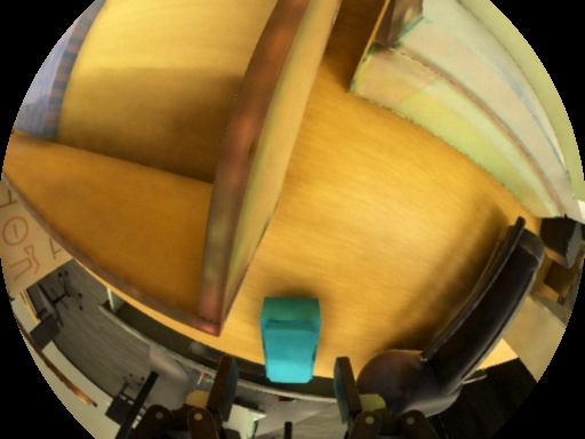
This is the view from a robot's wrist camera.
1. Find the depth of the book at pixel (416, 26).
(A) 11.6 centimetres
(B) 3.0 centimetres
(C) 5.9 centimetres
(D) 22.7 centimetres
(B) 3.0 centimetres
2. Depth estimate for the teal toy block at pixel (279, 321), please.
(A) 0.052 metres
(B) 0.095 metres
(B) 0.095 metres
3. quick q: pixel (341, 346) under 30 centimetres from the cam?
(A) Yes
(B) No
(A) Yes
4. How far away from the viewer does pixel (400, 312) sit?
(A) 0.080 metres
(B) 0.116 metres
(B) 0.116 metres
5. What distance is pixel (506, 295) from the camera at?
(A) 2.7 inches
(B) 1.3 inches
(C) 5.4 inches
(A) 2.7 inches
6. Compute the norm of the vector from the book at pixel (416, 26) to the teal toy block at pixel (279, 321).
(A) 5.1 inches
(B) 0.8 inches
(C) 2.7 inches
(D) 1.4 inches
(A) 5.1 inches
